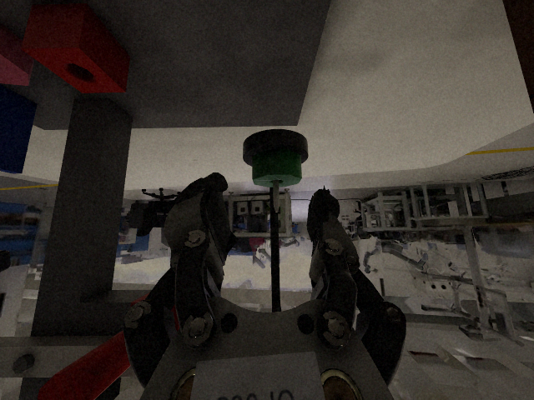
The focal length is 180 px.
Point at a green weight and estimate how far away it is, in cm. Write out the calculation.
Position in the image: (289, 162)
Edge pixels: (251, 168), (301, 168)
Span in pixels = 301 - 251 = 50 px
True span ≈ 3.9 cm
Distance = focal length · true span / span in pixels = 180 · 3.9 / 50 = 14.0 cm
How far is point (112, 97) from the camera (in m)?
0.17
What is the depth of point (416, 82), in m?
0.17
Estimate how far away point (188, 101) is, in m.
0.18
